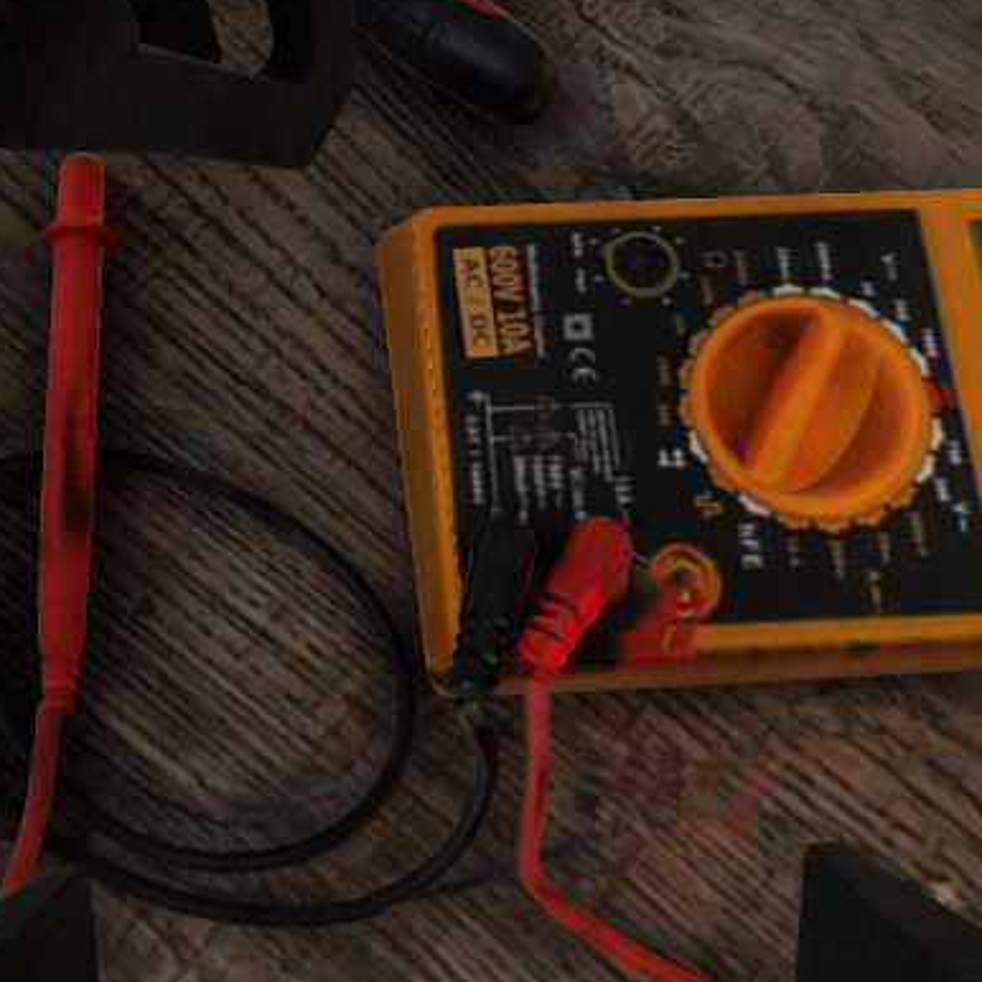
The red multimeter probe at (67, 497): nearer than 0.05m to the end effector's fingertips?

no

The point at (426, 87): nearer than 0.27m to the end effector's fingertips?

yes

